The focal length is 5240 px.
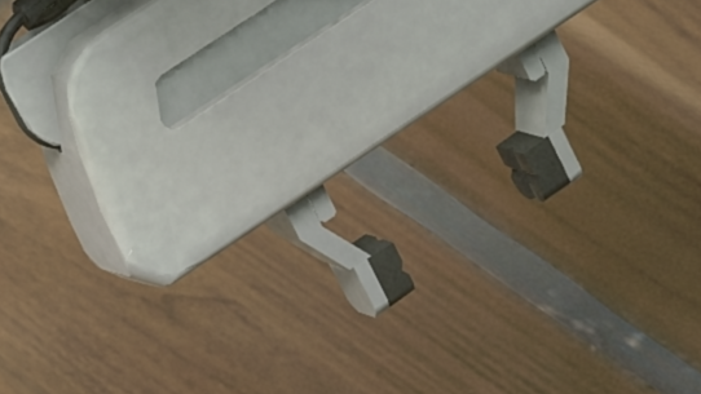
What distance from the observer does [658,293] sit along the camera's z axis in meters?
1.834

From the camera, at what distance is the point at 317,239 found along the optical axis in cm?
149.8

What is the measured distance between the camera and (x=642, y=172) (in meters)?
1.865

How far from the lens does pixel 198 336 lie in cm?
182.5

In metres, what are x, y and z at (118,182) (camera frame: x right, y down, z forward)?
(-0.065, -0.004, 1.459)

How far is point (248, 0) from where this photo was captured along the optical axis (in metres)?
1.470

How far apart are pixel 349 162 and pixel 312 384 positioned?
33.0 centimetres

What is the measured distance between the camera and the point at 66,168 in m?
1.471

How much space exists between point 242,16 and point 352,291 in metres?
0.097

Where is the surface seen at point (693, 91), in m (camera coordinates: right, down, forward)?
(0.123, -0.038, 1.886)

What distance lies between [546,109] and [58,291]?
1.164ft

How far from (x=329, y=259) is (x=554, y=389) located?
12.57 inches

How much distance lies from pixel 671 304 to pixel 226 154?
0.390 metres

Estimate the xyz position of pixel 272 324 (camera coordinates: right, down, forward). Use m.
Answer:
(-0.027, 0.045, 1.828)

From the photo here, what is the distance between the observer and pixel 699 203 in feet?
6.091

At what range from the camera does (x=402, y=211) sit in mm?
1856

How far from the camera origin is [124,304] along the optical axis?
183.4cm

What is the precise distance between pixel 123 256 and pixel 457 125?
1.400 ft
